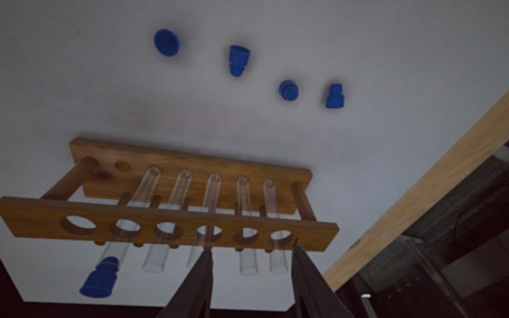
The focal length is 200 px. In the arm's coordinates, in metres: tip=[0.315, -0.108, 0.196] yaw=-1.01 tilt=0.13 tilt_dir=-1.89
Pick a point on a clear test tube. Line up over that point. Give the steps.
Clear test tube: pixel (161, 250)
Going straight down, the gripper lands at: (242, 133)
Gap right in the picture ≈ -0.060 m
Gap up in the picture ≈ -0.034 m
Picture right, in the arm's axes = (cos(yaw), sin(yaw)) = (cos(-1.01), sin(-1.01)) = (0.532, -0.847)
Picture up, in the arm's axes = (-sin(yaw), cos(yaw)) = (0.847, 0.532)
Move = gap right * picture right + gap up * picture up = -0.060 * (0.532, -0.847) + (-0.034) * (0.847, 0.532) = (-0.061, 0.033) m
New position = tip + move = (0.315, -0.108) + (-0.061, 0.033) = (0.254, -0.075) m
Distance to move = sqrt((-0.061)^2 + 0.033^2) = 0.069 m
Lined up before the move (within 0.02 m)? 0.069 >= 0.02, so no
